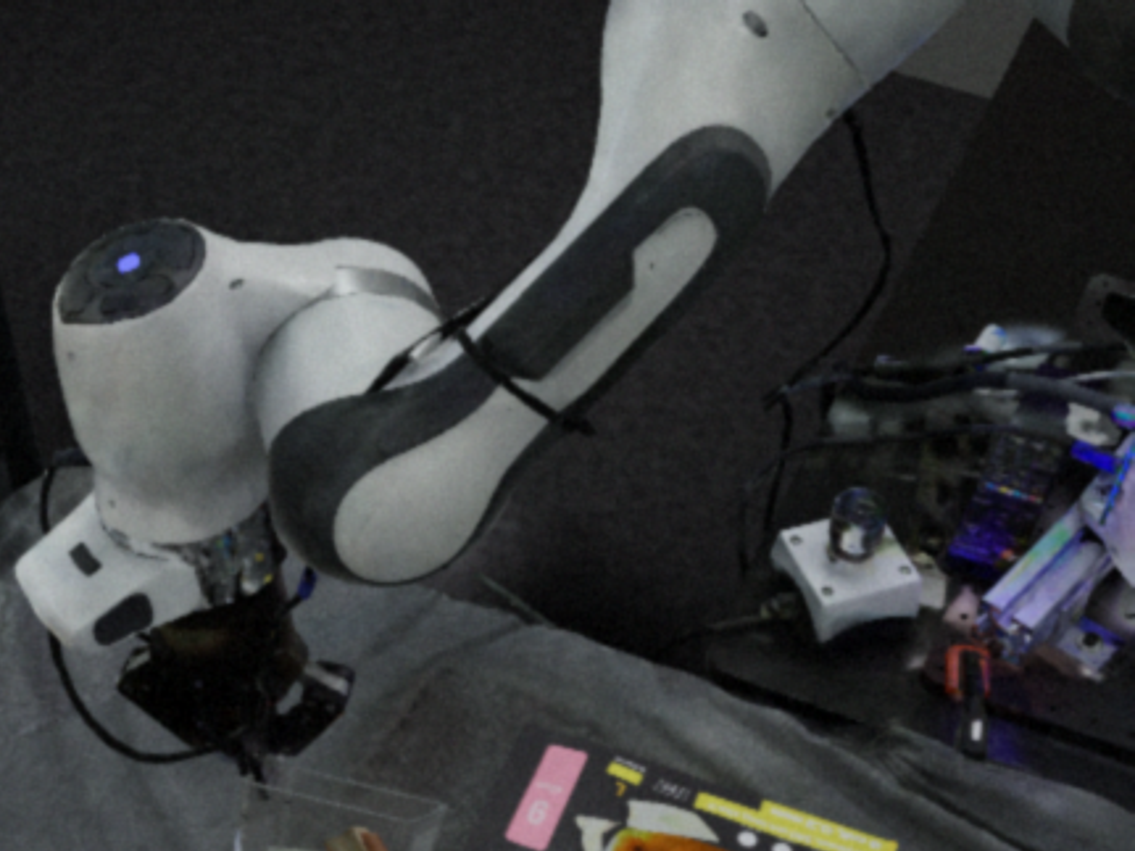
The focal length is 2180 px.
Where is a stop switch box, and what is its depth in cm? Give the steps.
Pixel: (862, 599)
Edge pixels: (758, 615), (902, 551)
Size in the image = sqrt((902 - 758)^2 + (615 - 551)^2) = 158 px
Real size: about 10.5 cm
Distance = focal length * real size / size in the image = 2180 * 10.5 / 158 = 144.9 cm
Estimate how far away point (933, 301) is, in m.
1.704
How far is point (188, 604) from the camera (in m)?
1.047
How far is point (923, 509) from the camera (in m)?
1.541
